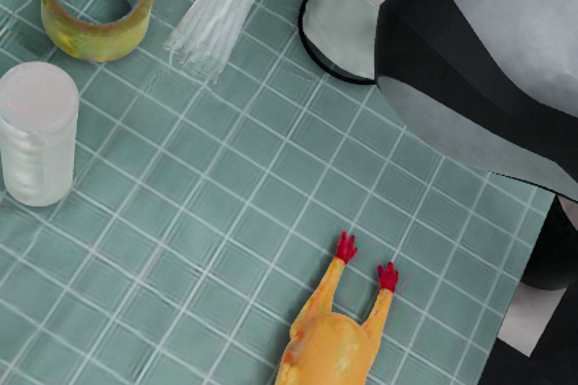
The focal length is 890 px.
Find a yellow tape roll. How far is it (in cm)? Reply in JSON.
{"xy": [86, 41], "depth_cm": 82.7}
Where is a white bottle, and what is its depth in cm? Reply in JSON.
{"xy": [28, 187], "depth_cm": 74.6}
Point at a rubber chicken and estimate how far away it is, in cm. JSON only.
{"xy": [323, 338], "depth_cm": 73.5}
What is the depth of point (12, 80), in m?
0.659
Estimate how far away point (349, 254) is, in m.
0.808
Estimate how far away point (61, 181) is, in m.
0.757
